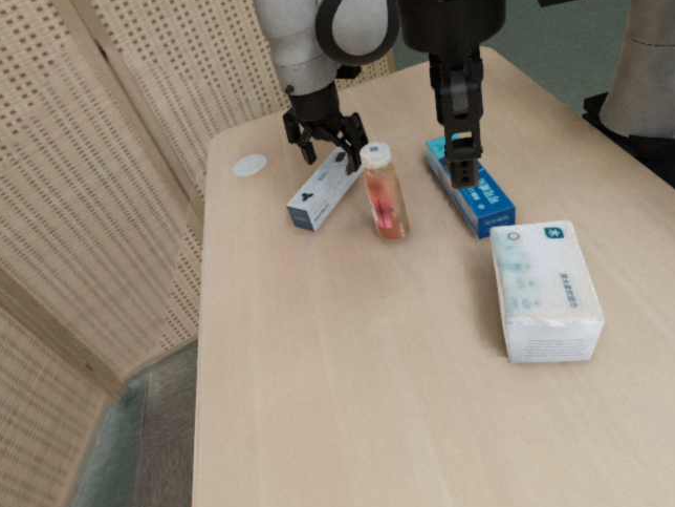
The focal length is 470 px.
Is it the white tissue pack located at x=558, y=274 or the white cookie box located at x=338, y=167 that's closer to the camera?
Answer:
the white tissue pack
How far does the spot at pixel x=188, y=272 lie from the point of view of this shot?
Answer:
1.413 meters, roughly.
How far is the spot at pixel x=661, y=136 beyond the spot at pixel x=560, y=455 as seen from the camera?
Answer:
By about 0.236 meters.
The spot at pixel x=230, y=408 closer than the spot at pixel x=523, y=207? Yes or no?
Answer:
yes
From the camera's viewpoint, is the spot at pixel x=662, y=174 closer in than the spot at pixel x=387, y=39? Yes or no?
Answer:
no
